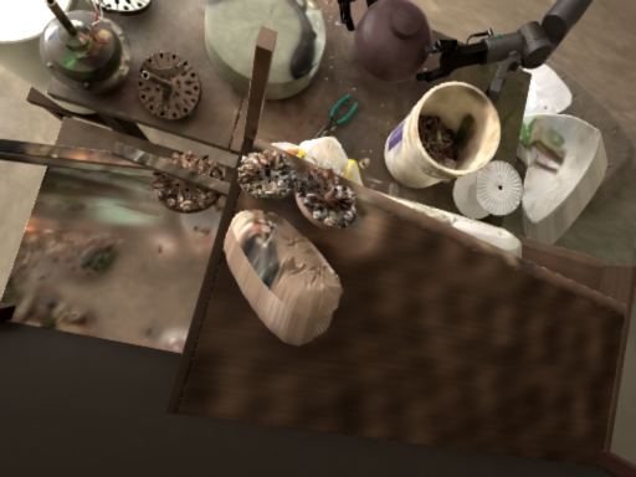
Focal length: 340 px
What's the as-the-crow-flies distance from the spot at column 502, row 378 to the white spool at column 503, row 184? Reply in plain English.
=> About 45.7 cm apart.
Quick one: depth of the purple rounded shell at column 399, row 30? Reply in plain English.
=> Close to 74.5 cm.
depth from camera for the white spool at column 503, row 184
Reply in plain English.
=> Approximately 85.1 cm.
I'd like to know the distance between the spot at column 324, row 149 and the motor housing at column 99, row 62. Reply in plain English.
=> Looks like 47.1 cm.
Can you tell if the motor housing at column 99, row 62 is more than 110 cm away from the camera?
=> Nope.
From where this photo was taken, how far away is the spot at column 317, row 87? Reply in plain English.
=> The camera is 85.4 cm from the spot at column 317, row 87.
